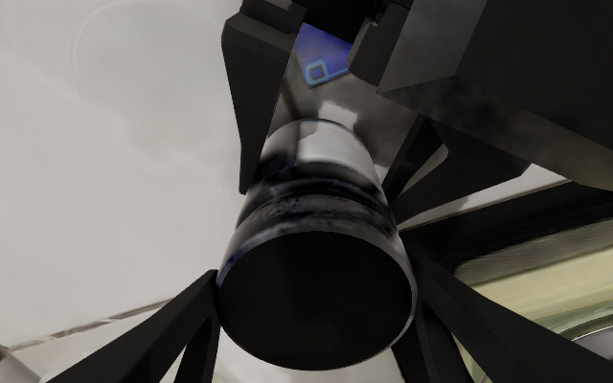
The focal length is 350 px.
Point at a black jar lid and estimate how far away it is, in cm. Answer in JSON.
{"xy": [348, 265], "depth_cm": 10.2}
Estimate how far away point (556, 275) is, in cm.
16.9
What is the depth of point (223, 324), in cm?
11.4
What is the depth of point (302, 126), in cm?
16.6
